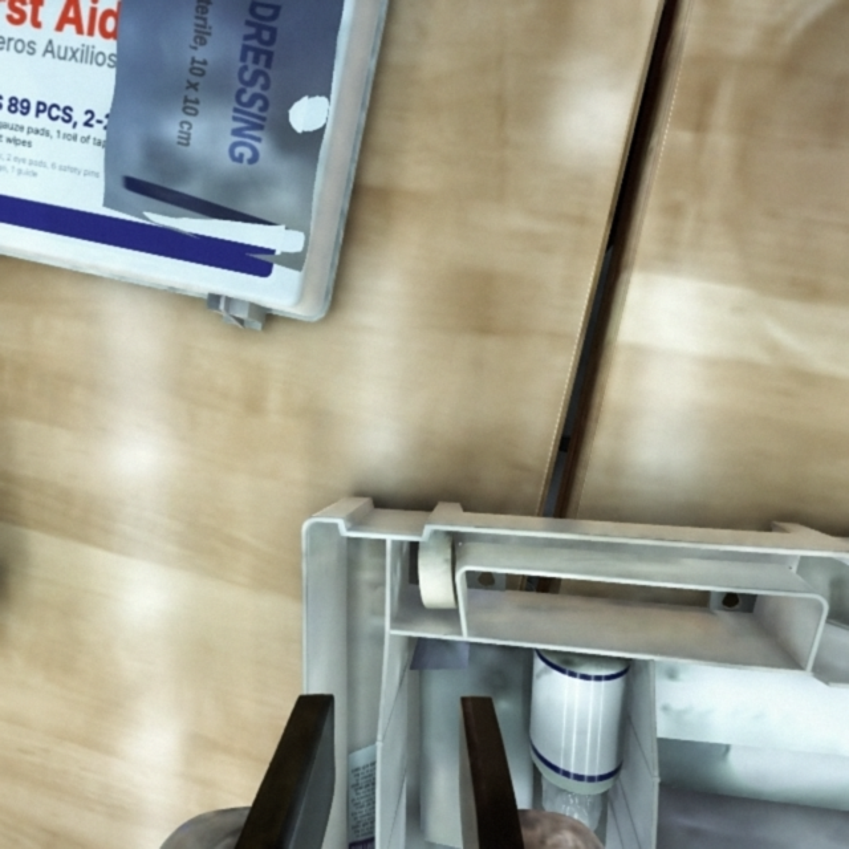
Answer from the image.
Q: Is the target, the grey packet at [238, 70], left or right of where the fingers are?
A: Left
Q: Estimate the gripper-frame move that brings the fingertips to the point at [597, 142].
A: Right: 7.1 centimeters, then up: 16.6 centimeters, then forward: 9.5 centimeters
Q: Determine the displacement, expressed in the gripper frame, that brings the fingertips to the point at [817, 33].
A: Right: 14.4 centimeters, then up: 19.7 centimeters, then forward: 8.4 centimeters
